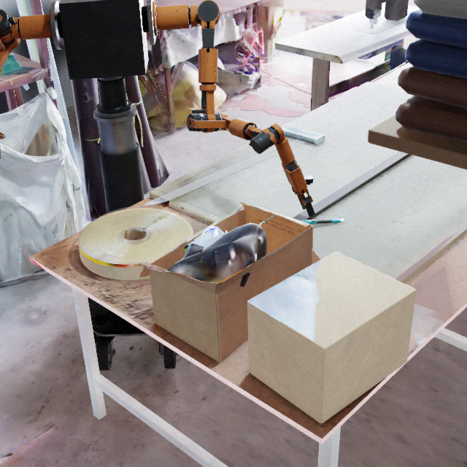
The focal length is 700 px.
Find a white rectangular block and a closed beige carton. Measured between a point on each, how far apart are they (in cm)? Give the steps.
White rectangular block: at (308, 135), depth ≈ 301.2 cm
Closed beige carton: at (301, 336), depth ≈ 160.5 cm
Gap across the image ≈ 73.5 cm
Depth gap = 301.2 - 160.5 = 140.7 cm
Total distance = √(gap across the image² + depth gap²) = √(73.5² + 140.7²) = 158.7 cm
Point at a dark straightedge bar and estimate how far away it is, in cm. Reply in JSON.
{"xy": [388, 162], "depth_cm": 275.3}
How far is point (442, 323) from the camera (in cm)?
195.1
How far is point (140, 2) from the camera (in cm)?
242.4
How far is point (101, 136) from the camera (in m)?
2.699
